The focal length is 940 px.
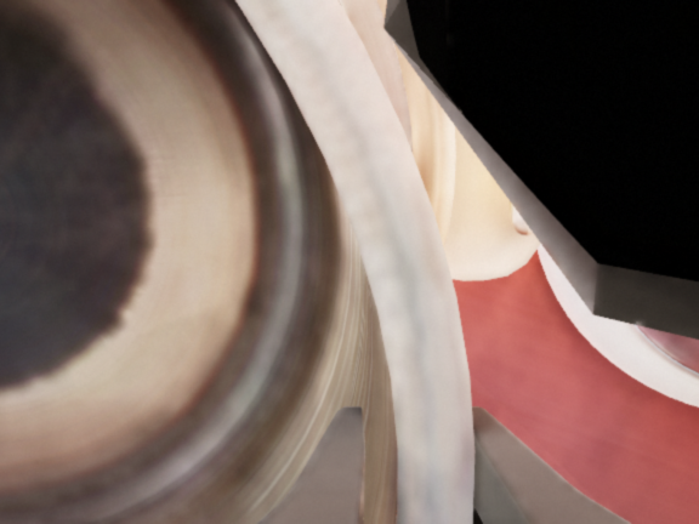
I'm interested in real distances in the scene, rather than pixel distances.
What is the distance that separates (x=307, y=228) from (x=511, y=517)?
14.7 centimetres

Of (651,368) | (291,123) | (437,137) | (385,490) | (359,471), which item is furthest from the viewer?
(651,368)

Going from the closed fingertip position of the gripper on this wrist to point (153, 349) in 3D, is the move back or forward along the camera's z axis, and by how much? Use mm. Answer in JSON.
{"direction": "forward", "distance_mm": 126}

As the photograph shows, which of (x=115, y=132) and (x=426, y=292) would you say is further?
(x=115, y=132)

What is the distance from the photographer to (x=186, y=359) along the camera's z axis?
0.854 ft

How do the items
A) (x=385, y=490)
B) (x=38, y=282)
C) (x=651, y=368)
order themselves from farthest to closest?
1. (x=651, y=368)
2. (x=38, y=282)
3. (x=385, y=490)

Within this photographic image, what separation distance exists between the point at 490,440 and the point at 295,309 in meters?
0.135

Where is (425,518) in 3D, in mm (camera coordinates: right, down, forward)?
(10, 33, 121)

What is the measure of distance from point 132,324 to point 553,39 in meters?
0.244

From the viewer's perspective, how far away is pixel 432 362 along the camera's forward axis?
114mm

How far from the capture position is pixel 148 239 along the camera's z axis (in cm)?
25.0

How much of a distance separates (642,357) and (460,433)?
412mm

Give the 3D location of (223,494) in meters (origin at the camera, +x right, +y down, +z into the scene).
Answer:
(-0.034, 0.062, 0.252)

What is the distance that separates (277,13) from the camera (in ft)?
0.331

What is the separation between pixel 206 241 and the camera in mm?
251

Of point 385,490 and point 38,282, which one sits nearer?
point 385,490

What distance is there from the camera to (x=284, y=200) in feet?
0.788

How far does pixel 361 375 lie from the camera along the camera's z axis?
187 millimetres

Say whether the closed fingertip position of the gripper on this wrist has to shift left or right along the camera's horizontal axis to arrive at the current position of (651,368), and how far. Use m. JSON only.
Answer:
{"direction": "right", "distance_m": 0.152}

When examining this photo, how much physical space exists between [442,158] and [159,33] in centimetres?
10.5

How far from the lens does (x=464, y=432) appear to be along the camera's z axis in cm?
11.7

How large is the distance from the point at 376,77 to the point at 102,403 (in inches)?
7.43

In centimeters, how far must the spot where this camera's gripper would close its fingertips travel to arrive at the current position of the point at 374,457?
2.3

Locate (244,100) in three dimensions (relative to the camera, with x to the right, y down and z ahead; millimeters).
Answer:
(-26, -40, 234)

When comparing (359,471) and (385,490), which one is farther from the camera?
(385,490)

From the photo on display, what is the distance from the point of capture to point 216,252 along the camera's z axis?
0.251m

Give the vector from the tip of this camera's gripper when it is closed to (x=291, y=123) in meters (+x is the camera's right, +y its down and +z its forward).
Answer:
(-0.023, -0.060, 0.095)
